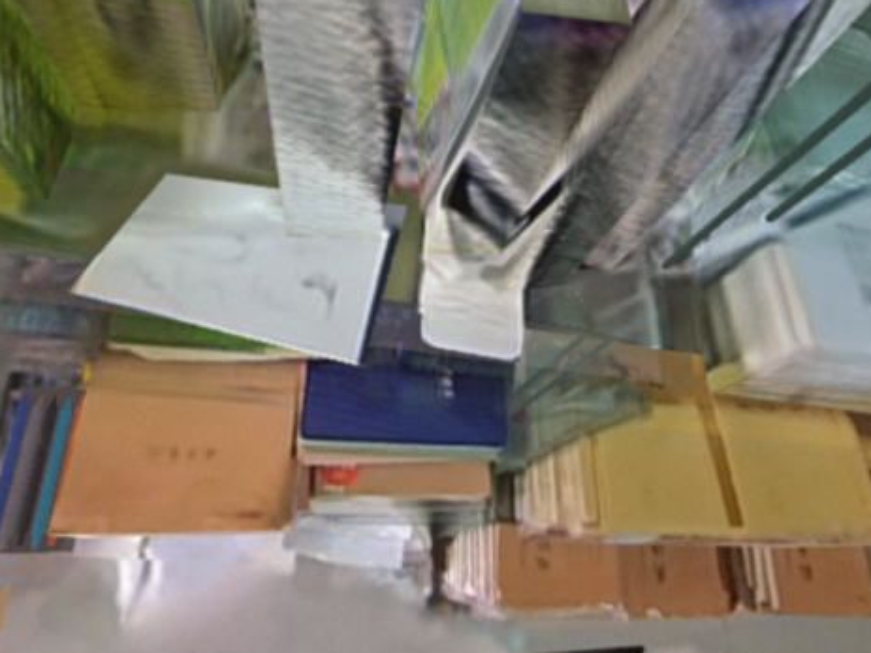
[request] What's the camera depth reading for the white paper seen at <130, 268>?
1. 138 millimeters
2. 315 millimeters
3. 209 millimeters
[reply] 3
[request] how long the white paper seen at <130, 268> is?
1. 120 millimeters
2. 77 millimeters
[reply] 1
